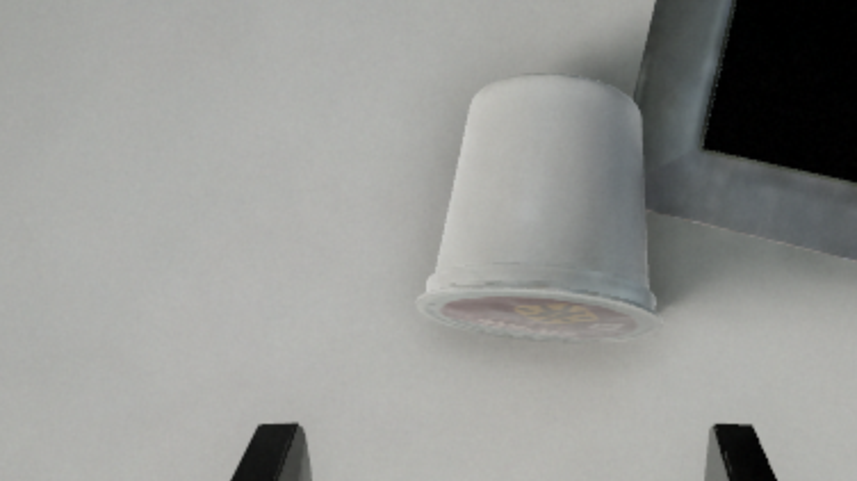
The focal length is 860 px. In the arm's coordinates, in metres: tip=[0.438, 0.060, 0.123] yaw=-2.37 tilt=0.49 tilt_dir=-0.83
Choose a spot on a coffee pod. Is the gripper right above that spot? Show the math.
Coffee pod: pixel (552, 263)
Spot straight below the gripper: (506, 424)
Gap right in the image ≈ 0.008 m
Gap up in the image ≈ 0.033 m
Image right, in the arm's axes = (cos(yaw), sin(yaw)) = (cos(-2.37), sin(-2.37)) = (-0.717, -0.697)
Image up, in the arm's axes = (-sin(yaw), cos(yaw)) = (0.697, -0.717)
Move = gap right × image right + gap up × image up = 0.008 × (-0.717, -0.697) + 0.033 × (0.697, -0.717) = (0.017, -0.029) m
Goal = tip + move = (0.438, 0.060) + (0.017, -0.029) = (0.455, 0.031) m
Length of the move = √(0.017² + (-0.029)²) = 0.034 m
Lined up (within 0.02 m)? 0.034 ≥ 0.02, so no
